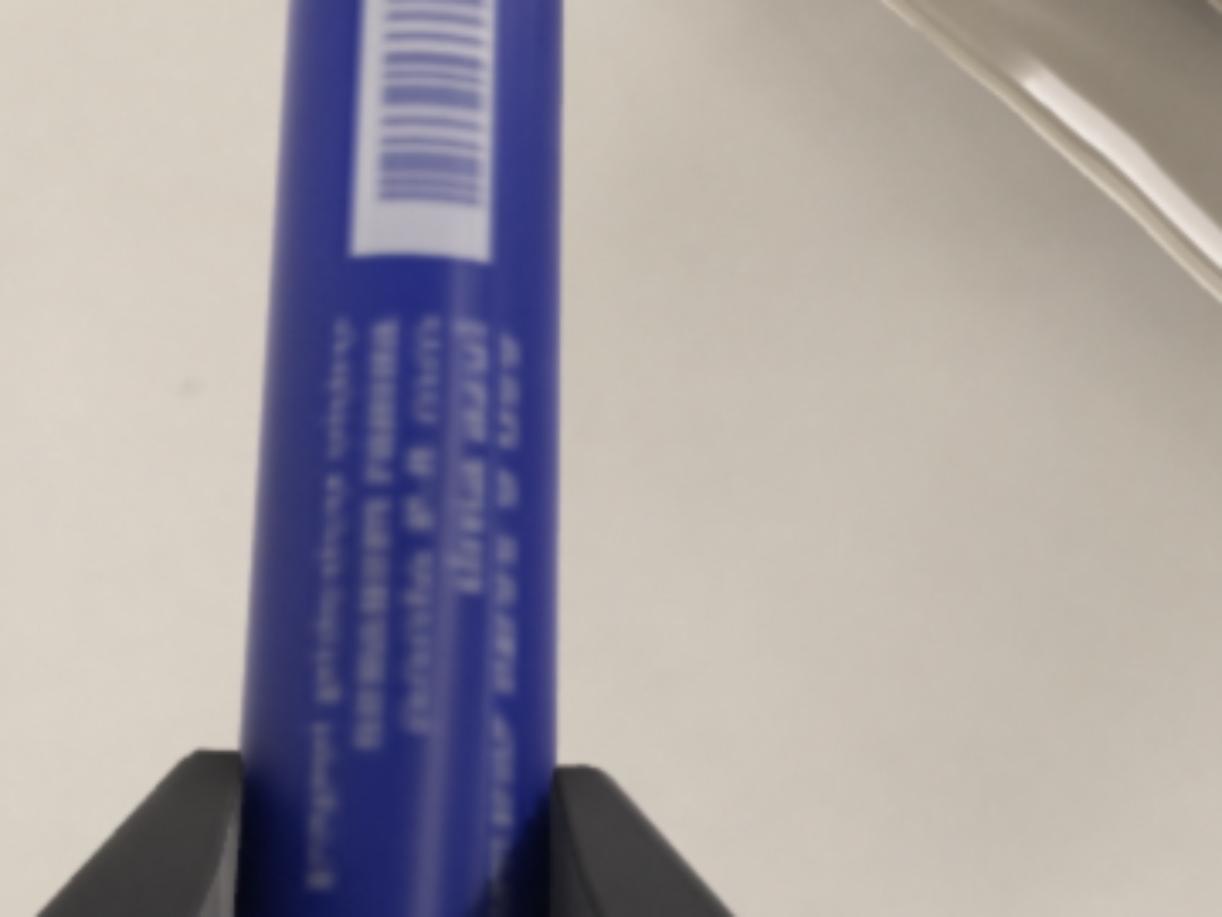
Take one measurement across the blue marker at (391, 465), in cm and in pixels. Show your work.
Real size ≈ 1.6 cm
Edge pixels: (258, 460), (559, 472)
Apparent size = √((559 - 258)² + (472 - 460)²) = 301 px
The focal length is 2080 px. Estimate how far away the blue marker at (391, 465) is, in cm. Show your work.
Depth = focal length × real size / apparent size = 2080 × 1.6 / 301 = 11.1 cm
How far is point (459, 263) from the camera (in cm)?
11.1
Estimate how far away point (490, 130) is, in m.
0.114
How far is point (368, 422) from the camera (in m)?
0.108
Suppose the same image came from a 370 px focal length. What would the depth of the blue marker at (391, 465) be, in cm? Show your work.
Depth = focal length × real size / apparent size = 370 × 1.6 / 301 = 2.0 cm
